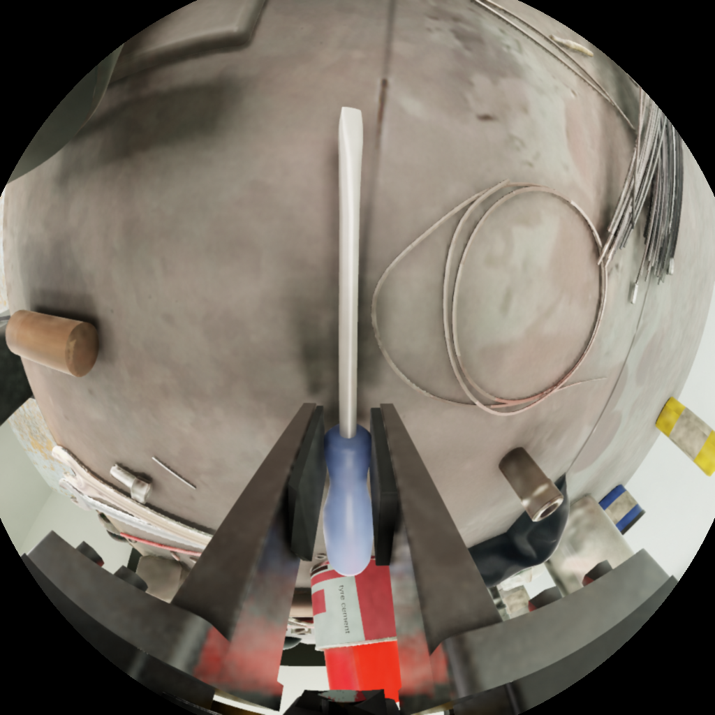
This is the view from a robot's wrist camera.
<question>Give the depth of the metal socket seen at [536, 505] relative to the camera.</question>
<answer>Looks like 104 millimetres.</answer>
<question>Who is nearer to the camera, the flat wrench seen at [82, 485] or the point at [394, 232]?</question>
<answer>Pretty sure it's the point at [394, 232].</answer>
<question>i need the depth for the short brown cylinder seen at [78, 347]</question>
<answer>Estimated at 63 millimetres.</answer>
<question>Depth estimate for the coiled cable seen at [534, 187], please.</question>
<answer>Close to 74 millimetres.</answer>
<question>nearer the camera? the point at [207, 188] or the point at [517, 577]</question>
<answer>It looks like the point at [207, 188] is nearer.</answer>
